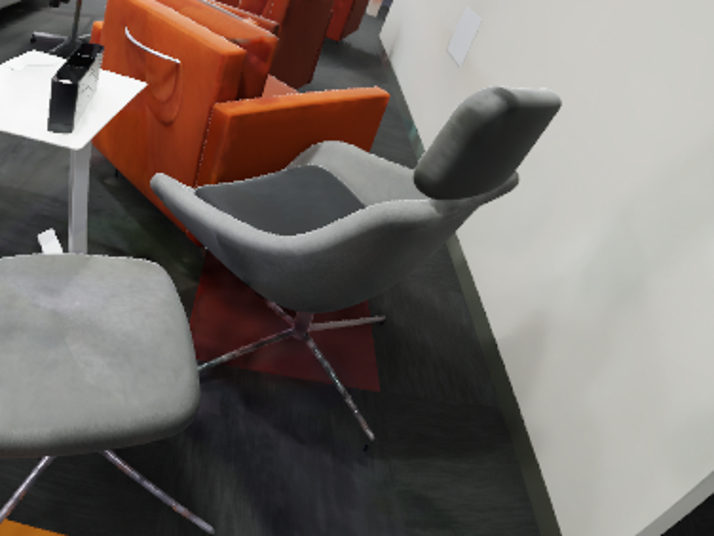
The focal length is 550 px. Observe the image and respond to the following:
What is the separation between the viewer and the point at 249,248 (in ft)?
3.546

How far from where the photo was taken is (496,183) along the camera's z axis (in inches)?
43.47

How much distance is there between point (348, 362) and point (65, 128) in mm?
1106

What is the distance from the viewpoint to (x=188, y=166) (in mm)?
1563

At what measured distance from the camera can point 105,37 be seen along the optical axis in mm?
1663

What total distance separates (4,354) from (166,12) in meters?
1.131

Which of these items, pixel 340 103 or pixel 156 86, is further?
pixel 340 103

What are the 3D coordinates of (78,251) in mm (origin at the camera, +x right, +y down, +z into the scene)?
(-726, -42, 1307)

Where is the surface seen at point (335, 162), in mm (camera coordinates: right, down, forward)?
(-71, -335, 1728)

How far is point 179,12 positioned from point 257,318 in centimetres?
101.0

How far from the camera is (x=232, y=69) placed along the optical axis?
54.98 inches

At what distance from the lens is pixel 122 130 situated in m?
1.735

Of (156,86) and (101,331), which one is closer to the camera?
(101,331)

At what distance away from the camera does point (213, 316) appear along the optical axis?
1.691 metres

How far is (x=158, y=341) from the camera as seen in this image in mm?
991

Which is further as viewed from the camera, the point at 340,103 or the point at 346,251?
the point at 340,103

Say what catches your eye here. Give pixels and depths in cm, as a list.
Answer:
- grey lounge chair (306, 257): 102.7 cm
- footstool (37, 373): 82.9 cm

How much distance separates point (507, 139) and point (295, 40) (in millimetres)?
1973
